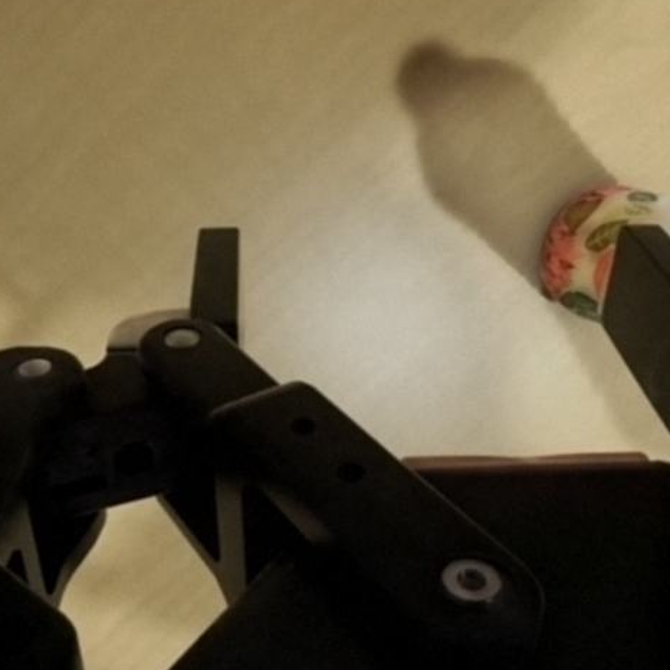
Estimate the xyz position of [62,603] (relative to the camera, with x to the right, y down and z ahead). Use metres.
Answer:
(-0.125, 0.123, 0.395)

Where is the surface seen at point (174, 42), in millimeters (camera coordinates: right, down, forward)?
(-62, -113, 346)

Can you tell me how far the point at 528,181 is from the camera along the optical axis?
429 millimetres

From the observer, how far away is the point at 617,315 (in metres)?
0.163

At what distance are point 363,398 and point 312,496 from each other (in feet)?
1.129

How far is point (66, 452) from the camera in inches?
4.39

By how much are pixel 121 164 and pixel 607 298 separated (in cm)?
23.6

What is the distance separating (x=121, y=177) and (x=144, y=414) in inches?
10.10

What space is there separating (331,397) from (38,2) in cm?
20.9

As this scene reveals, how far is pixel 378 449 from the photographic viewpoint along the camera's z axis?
0.296 ft

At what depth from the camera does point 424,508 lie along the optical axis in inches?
3.25

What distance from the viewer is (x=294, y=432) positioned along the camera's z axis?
0.303 feet

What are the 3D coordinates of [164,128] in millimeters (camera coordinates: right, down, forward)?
(-68, -82, 353)

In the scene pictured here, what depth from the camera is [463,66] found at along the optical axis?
0.398 meters

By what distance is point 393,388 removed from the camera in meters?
0.433

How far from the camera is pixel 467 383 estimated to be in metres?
0.450
